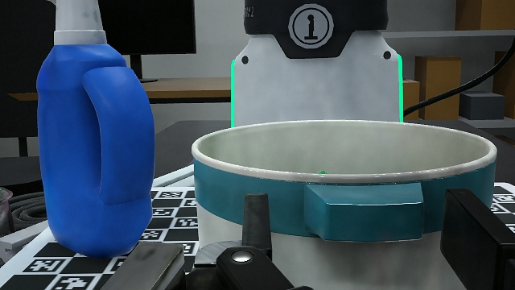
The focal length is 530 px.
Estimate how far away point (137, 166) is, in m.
0.25
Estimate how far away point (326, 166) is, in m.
0.29
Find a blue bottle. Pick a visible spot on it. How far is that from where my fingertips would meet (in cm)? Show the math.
Where the fingertips would meet: at (352, 213), depth ≈ 17.1 cm
Blue bottle: at (118, 124), depth ≈ 23.7 cm
Ahead = object depth - fingertip depth = 23.7 - 17.1 = 6.6 cm
Right of the fingertips ≈ -9.2 cm
Down from the fingertips ≈ -3.1 cm
Total distance = sqrt(ahead^2 + right^2 + down^2) = sqrt(6.6^2 + (-9.2)^2 + (-3.1)^2) = 11.7 cm
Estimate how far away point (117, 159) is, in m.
0.24
